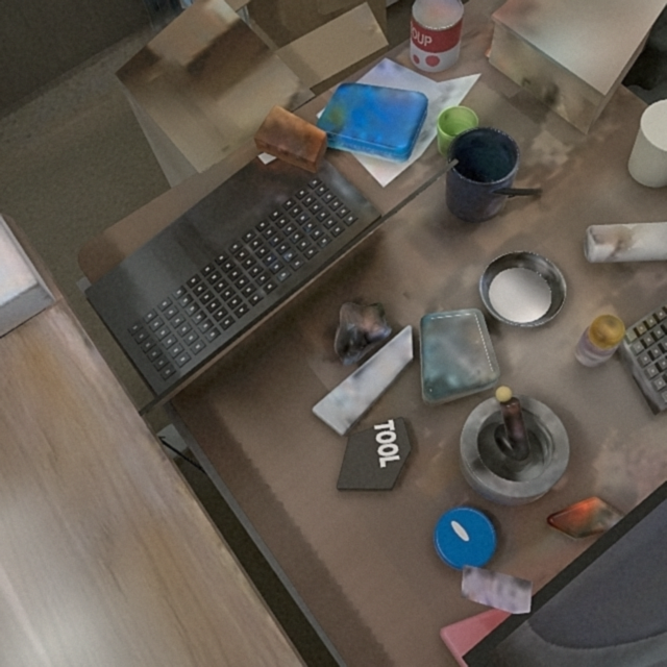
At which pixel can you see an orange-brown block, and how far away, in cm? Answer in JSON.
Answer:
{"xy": [279, 136], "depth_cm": 88.0}

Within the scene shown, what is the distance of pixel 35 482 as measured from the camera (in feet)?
2.105

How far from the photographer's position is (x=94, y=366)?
685 mm

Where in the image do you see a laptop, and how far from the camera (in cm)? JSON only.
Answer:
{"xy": [201, 274], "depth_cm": 83.7}

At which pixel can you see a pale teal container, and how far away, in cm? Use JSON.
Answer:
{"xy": [461, 353], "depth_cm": 74.1}

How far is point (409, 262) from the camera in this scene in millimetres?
838

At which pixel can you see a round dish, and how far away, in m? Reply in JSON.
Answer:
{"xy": [535, 301], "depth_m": 0.798}

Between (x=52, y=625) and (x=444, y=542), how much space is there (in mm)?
371

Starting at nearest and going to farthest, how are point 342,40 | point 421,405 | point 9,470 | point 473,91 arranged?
point 9,470 < point 421,405 < point 473,91 < point 342,40

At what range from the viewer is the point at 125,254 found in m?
0.874

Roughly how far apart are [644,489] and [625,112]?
501mm

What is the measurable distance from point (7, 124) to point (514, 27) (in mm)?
1667

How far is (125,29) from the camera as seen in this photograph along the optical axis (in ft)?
6.661

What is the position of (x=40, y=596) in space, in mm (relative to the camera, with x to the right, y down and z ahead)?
(-260, 233, 600)

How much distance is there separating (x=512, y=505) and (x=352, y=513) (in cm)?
16.8

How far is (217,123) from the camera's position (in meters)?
0.949

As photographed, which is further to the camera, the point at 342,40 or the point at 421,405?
the point at 342,40

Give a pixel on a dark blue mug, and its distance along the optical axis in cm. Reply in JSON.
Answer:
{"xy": [477, 165], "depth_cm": 86.0}

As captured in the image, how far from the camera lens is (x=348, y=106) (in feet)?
2.960

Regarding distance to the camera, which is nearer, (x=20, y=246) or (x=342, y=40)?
(x=20, y=246)

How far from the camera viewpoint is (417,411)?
761 millimetres

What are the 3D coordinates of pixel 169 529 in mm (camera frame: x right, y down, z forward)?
(-149, 178, 614)
